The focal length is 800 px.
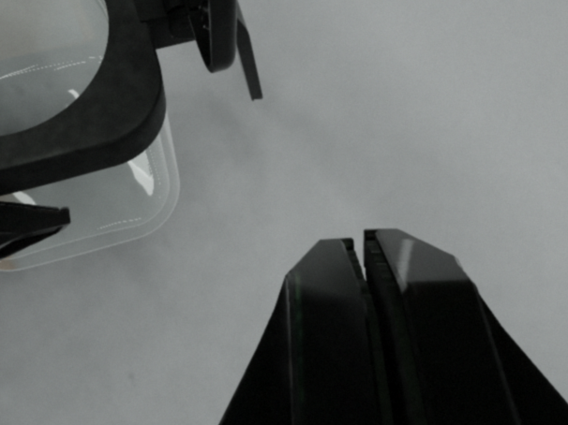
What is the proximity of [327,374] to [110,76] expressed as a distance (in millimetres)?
143

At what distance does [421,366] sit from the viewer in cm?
6.8

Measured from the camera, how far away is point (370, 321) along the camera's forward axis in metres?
0.08

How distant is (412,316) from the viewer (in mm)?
74

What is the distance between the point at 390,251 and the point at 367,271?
1.2 cm

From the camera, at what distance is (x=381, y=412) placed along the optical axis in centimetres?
6.6

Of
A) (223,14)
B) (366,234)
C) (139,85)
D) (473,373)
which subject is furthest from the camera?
(139,85)

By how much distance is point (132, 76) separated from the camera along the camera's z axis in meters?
0.20

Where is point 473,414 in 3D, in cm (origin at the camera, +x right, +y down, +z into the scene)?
(1.5, 1.6, 6.3)

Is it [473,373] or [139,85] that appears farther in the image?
[139,85]

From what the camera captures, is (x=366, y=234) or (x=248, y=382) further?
(x=366, y=234)

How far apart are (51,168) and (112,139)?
0.02m

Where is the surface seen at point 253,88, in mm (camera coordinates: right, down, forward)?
(-9, -39, 253)

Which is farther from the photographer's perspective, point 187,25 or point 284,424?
point 187,25

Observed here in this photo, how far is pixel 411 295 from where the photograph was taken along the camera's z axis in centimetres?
7.6

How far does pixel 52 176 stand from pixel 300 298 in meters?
0.13

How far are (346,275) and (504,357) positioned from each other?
1.9cm

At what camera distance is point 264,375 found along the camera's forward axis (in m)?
0.08

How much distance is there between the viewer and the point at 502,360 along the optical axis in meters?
0.08

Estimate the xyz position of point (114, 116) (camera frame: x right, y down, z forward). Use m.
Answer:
(-0.040, -0.023, 0.193)

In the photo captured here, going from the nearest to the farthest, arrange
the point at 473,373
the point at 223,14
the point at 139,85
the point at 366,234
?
the point at 473,373, the point at 366,234, the point at 223,14, the point at 139,85

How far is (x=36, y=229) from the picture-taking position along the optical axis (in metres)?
0.21

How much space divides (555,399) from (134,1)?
16.0 cm
